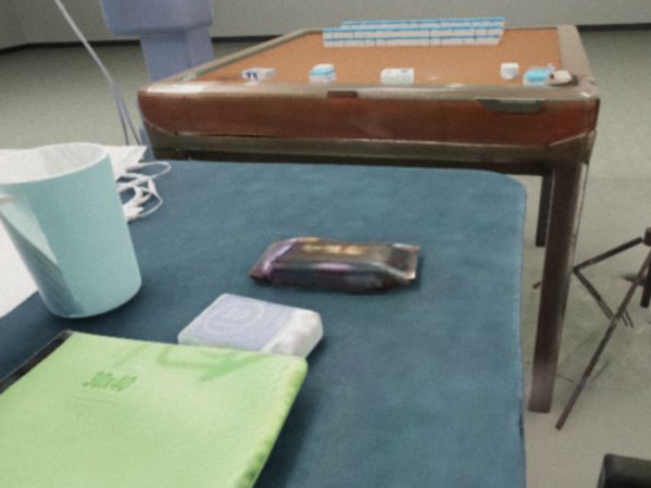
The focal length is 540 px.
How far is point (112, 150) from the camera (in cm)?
68.6
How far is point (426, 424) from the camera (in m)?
0.276
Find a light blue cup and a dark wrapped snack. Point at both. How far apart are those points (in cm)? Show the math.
Light blue cup: at (79, 190), depth: about 33.4 cm
Dark wrapped snack: at (324, 255), depth: about 39.9 cm
Difference across the image: about 14.9 cm
Depth difference = 39.9 - 33.4 = 6.5 cm
Straight-line distance = sqrt(difference across the image^2 + depth difference^2) = sqrt(14.9^2 + 6.5^2) = 16.3 cm
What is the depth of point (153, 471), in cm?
22.7
